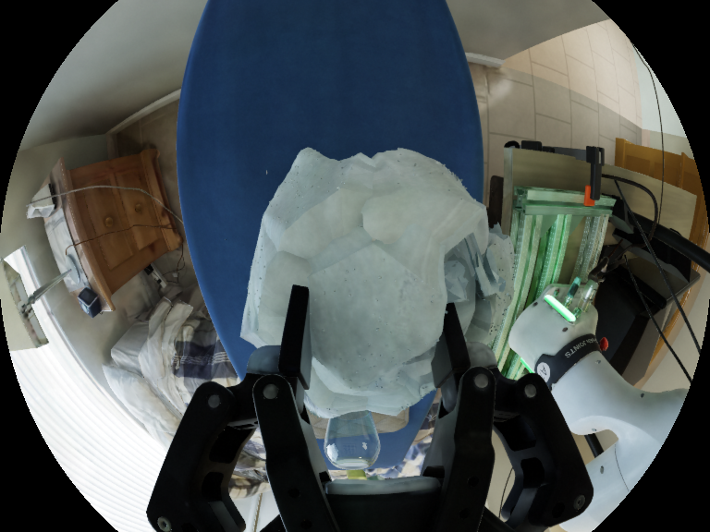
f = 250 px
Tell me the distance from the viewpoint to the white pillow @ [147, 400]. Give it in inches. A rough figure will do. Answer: Looks like 27 in.
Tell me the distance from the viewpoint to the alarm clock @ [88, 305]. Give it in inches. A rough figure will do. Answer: Looks like 21 in.
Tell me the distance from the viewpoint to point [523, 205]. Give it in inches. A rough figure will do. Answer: Looks like 12 in.
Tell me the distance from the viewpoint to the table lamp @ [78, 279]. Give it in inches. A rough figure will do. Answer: Looks like 21 in.
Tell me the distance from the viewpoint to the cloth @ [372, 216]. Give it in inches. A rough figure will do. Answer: Looks like 3 in.
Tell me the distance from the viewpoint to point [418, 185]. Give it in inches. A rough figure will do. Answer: Looks like 3 in.
